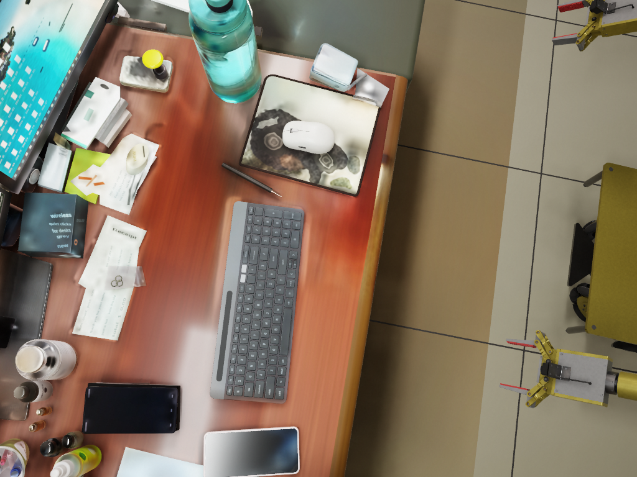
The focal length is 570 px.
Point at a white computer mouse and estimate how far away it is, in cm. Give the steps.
Position in the image: (304, 133)
Opposite edges: (283, 131), (334, 141)
Size in the image = sqrt((334 - 283)**2 + (141 - 131)**2) = 52 px
Real size ~ 10.3 cm
Distance = focal length * real size / size in the image = 570 * 10.3 / 52 = 112.9 cm
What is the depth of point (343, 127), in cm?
115.4
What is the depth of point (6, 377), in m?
1.004
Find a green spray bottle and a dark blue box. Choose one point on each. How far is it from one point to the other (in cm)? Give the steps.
Green spray bottle: pixel (84, 461), depth ~ 91.0 cm
Dark blue box: pixel (47, 227), depth ~ 103.1 cm
Difference across the image ~ 39.3 cm
Depth difference = 103.1 - 91.0 = 12.1 cm
Straight-line distance = sqrt(difference across the image**2 + depth difference**2) = sqrt(39.3**2 + 12.1**2) = 41.1 cm
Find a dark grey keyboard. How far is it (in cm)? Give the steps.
Position in the image: (257, 293)
Opposite edges: (247, 401), (269, 205)
Size in the image = sqrt((269 - 247)**2 + (401 - 205)**2) = 197 px
Real size ~ 36.1 cm
Distance = focal length * real size / size in the image = 570 * 36.1 / 197 = 104.5 cm
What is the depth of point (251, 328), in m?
1.042
